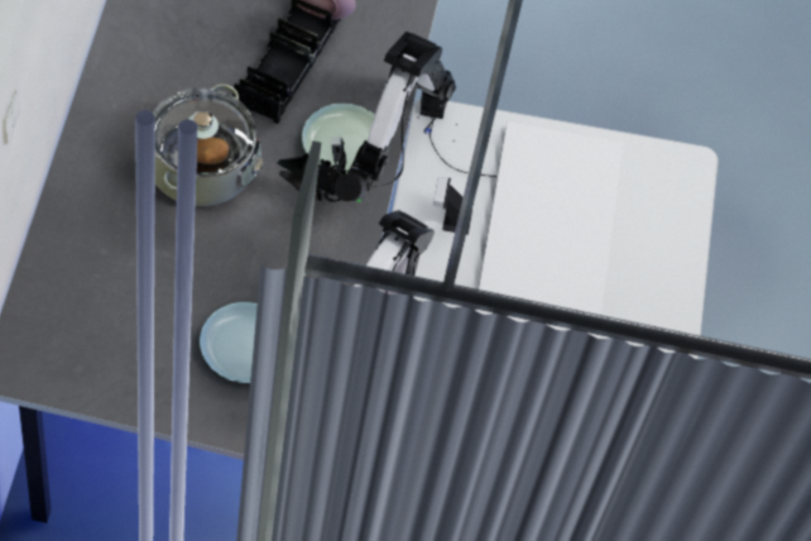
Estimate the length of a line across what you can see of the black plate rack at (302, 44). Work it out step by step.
Actual span ~ 11.3 cm
Edge pixels: (267, 47), (308, 72)
Apparent span = sqrt((308 - 267)**2 + (72 - 47)**2) = 48 px
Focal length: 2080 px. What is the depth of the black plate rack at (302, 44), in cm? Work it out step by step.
Distance = focal length * actual span / apparent span = 2080 * 11.3 / 48 = 489.7 cm
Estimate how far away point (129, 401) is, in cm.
440.8
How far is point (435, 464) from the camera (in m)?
2.766
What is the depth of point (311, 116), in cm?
479.7
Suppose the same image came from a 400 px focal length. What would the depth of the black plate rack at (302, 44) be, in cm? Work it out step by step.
Distance = focal length * actual span / apparent span = 400 * 11.3 / 48 = 94.2 cm
